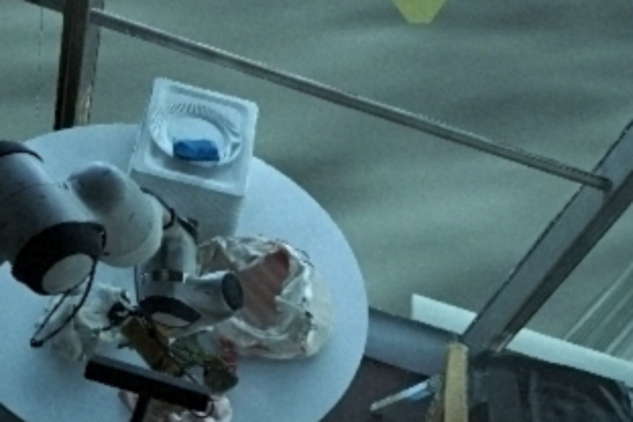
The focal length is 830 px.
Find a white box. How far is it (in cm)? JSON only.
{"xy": [220, 208], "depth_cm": 192.5}
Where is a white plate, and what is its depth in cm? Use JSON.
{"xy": [220, 129], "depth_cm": 202.6}
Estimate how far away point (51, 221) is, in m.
0.989
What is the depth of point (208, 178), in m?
1.917
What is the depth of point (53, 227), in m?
0.982
